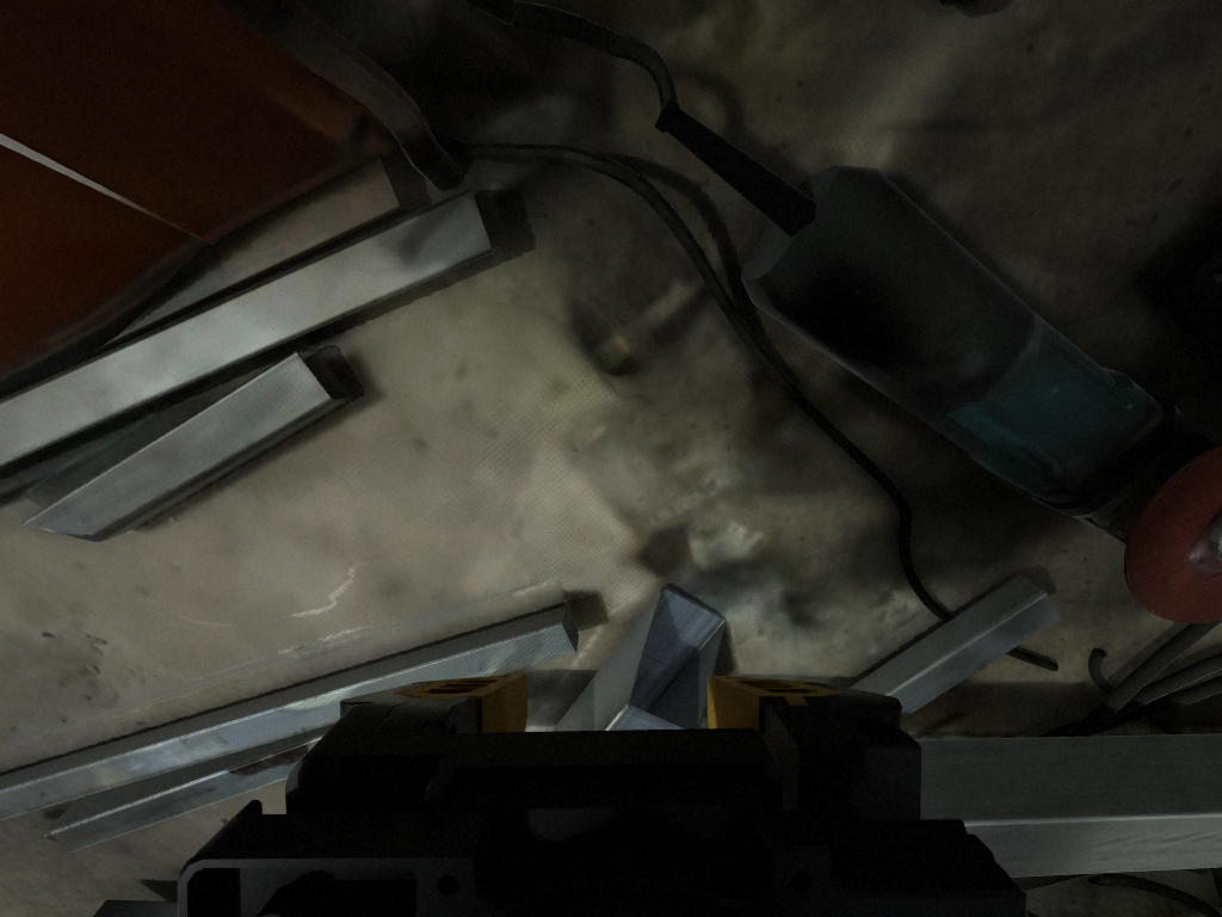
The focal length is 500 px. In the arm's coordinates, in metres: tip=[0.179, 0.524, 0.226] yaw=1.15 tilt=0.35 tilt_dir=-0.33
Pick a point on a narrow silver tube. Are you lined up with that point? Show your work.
Narrow silver tube: pixel (553, 642)
Spot straight below the gripper: (606, 500)
Gap right in the image ≈ -0.032 m
Gap up in the image ≈ -0.077 m
Image right, in the arm's axes = (cos(yaw), sin(yaw)) = (cos(1.15), sin(1.15)) = (0.408, 0.913)
Image up, in the arm's axes = (-sin(yaw), cos(yaw)) = (-0.913, 0.408)
Move = gap right × image right + gap up × image up = -0.032 × (0.408, 0.913) + (-0.077) × (-0.913, 0.408) = (0.057, -0.061) m
Goal = tip + move = (0.179, 0.524) + (0.057, -0.061) = (0.236, 0.463) m
Distance to move = √(0.057² + (-0.061)²) = 0.083 m
Lined up (within 0.02 m)? 0.083 ≥ 0.02, so no
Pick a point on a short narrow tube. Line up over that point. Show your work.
Short narrow tube: pixel (100, 508)
Spot straight below the gripper: (606, 500)
Gap right in the image ≈ -0.270 m
Gap up in the image ≈ 0.008 m
Image right, in the arm's axes = (cos(yaw), sin(yaw)) = (cos(1.15), sin(1.15)) = (0.408, 0.913)
Image up, in the arm's axes = (-sin(yaw), cos(yaw)) = (-0.913, 0.408)
Move = gap right × image right + gap up × image up = -0.270 × (0.408, 0.913) + 0.008 × (-0.913, 0.408) = (-0.117, -0.243) m
Goal = tip + move = (0.179, 0.524) + (-0.117, -0.243) = (0.062, 0.281) m
Distance to move = √((-0.117)² + (-0.243)²) = 0.270 m
Lined up before moving (within 0.02 m)? 0.270 ≥ 0.02, so no
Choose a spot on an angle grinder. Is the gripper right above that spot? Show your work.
Angle grinder: pixel (1048, 406)
Spot straight below the gripper: (606, 500)
Gap right in the image ≈ 0.187 m
Gap up in the image ≈ 0.072 m
Image right, in the arm's axes = (cos(yaw), sin(yaw)) = (cos(1.15), sin(1.15)) = (0.408, 0.913)
Image up, in the arm's axes = (-sin(yaw), cos(yaw)) = (-0.913, 0.408)
Move = gap right × image right + gap up × image up = 0.187 × (0.408, 0.913) + 0.072 × (-0.913, 0.408) = (0.011, 0.200) m
Goal = tip + move = (0.179, 0.524) + (0.011, 0.200) = (0.190, 0.724) m
Distance to move = √(0.011² + 0.200²) = 0.200 m
Lined up (within 0.02 m)? 0.200 ≥ 0.02, so no
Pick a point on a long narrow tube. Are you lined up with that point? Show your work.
Long narrow tube: pixel (82, 406)
Spot straight below the gripper: (606, 500)
Gap right in the image ≈ -0.250 m
Gap up in the image ≈ 0.066 m
Image right, in the arm's axes = (cos(yaw), sin(yaw)) = (cos(1.15), sin(1.15)) = (0.408, 0.913)
Image up, in the arm's axes = (-sin(yaw), cos(yaw)) = (-0.913, 0.408)
Move = gap right × image right + gap up × image up = -0.250 × (0.408, 0.913) + 0.066 × (-0.913, 0.408) = (-0.162, -0.201) m
Goal = tip + move = (0.179, 0.524) + (-0.162, -0.201) = (0.017, 0.323) m
Distance to move = √((-0.162)² + (-0.201)²) = 0.258 m
Lined up (within 0.02 m)? 0.258 ≥ 0.02, so no
